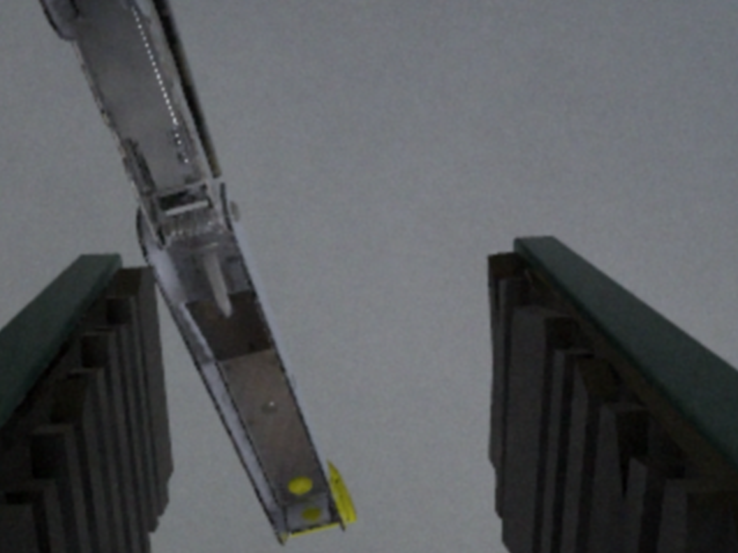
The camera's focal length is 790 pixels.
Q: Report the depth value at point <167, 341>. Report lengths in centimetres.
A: I'd say 32.3 cm.
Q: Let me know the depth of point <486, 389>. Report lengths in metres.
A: Around 0.332 m.
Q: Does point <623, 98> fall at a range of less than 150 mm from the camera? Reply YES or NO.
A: NO
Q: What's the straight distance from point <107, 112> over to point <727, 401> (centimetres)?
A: approx 9.0 cm
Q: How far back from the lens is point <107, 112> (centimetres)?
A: 10.8 cm from the camera.
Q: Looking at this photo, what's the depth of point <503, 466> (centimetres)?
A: I'd estimate 7.1 cm.
